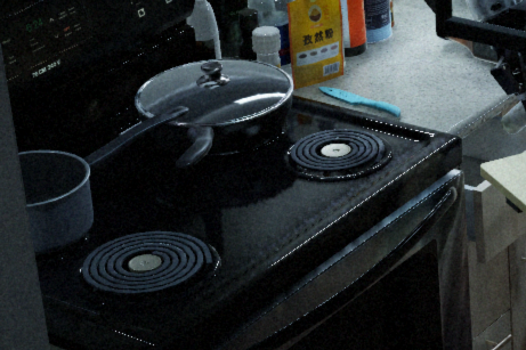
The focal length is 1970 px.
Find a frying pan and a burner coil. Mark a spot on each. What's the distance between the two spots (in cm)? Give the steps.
Frying pan: pixel (251, 133), depth: about 322.5 cm
Burner coil: pixel (148, 274), depth: about 290.4 cm
Gap in the image plane: about 25.9 cm
Depth gap = 322.5 - 290.4 = 32.1 cm
Distance = sqrt(gap in the image plane^2 + depth gap^2) = sqrt(25.9^2 + 32.1^2) = 41.2 cm
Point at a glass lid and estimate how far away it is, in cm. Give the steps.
Location: (243, 89)
Opposite edges: (136, 96), (293, 89)
Apparent size = sqrt((293 - 136)^2 + (96 - 89)^2) = 157 px
Physical size: about 26.5 cm
Depth = focal length * physical size / apparent size = 1970 * 26.5 / 157 = 332.5 cm
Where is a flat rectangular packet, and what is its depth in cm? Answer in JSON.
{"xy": [322, 37], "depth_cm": 359.1}
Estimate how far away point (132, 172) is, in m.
3.237
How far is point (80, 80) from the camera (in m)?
3.337
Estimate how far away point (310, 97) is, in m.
3.571
